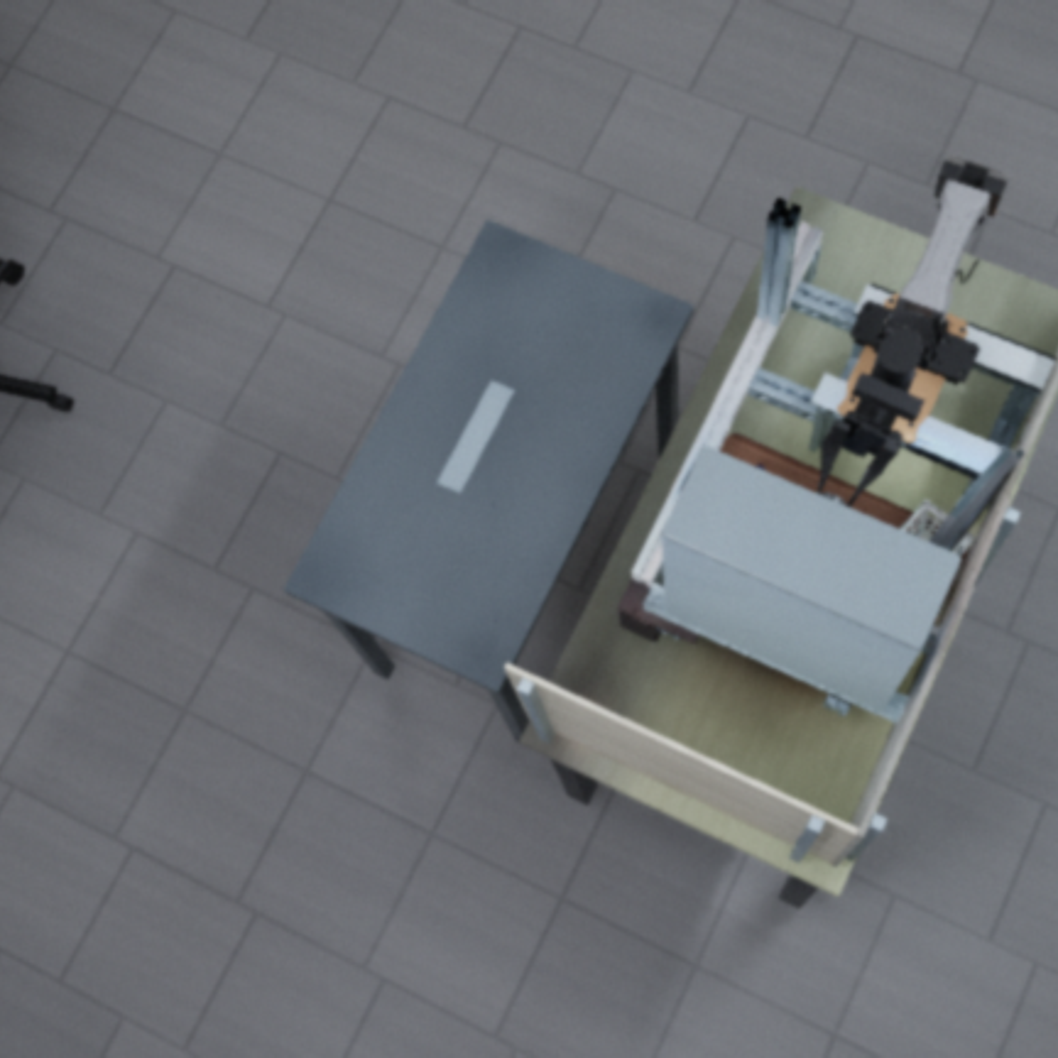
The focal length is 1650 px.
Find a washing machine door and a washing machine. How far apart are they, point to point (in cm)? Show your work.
Washing machine door: pixel (975, 493), depth ≈ 234.9 cm
Washing machine: pixel (775, 574), depth ≈ 219.0 cm
Difference in the image plane ≈ 32.7 cm
Depth difference = 234.9 − 219.0 = 15.9 cm
Distance = √(difference in the image plane² + depth difference²) = √(32.7² + 15.9²) = 36.4 cm
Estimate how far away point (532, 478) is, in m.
2.899
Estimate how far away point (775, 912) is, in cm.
336.8
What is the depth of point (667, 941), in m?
3.365
